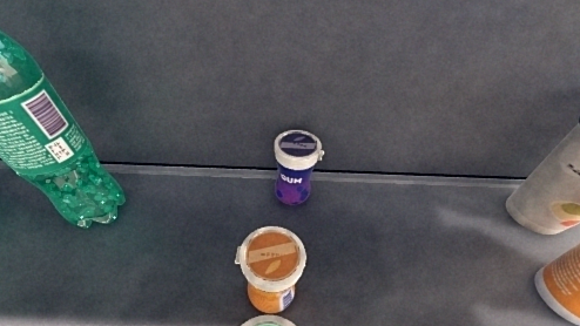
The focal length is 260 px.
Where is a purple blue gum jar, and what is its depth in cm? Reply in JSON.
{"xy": [301, 163], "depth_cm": 26.7}
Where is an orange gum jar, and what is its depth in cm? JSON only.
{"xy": [267, 246], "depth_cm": 20.2}
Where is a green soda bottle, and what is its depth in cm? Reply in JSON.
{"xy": [2, 73], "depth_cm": 17.6}
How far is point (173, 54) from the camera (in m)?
0.245
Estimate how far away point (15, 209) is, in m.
0.324
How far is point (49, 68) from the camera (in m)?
0.261
